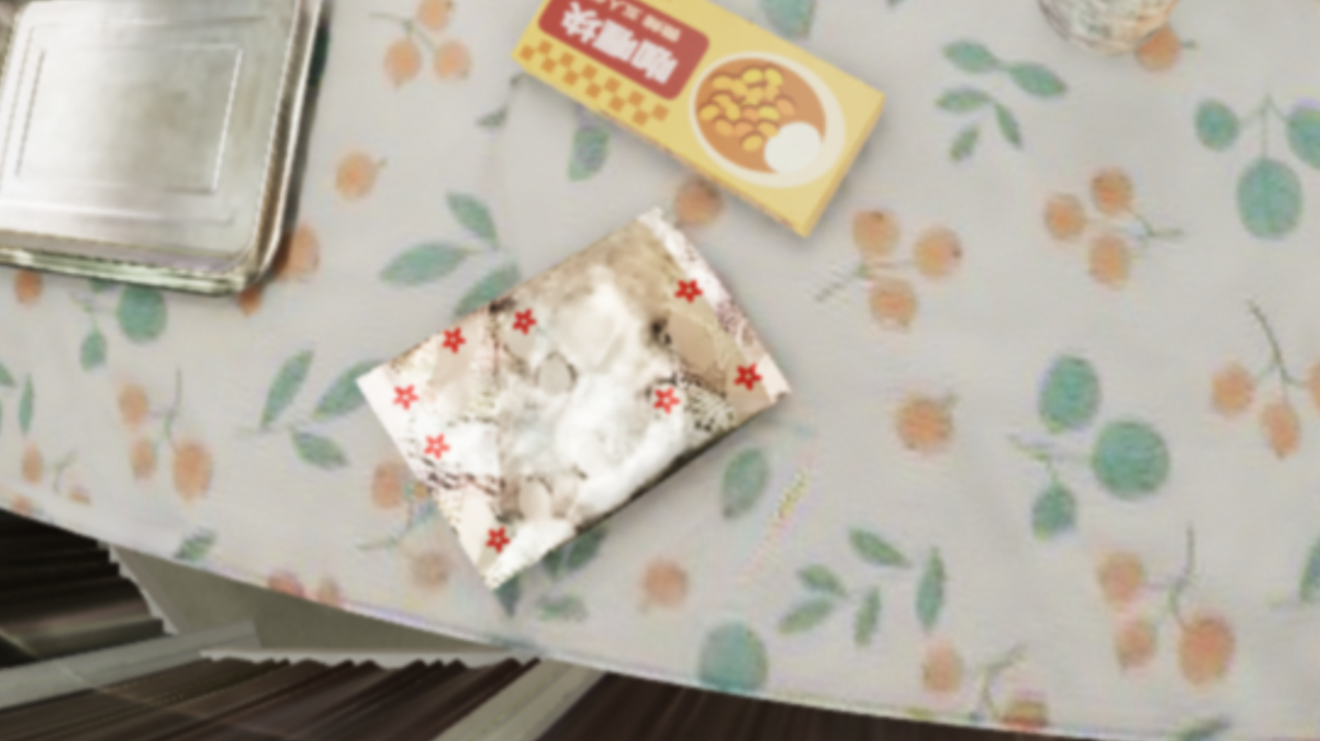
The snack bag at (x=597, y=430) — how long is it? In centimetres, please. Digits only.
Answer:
14.8
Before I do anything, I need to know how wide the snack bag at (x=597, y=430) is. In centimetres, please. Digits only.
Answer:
10.0
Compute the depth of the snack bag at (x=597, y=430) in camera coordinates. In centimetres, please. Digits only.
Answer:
41.8
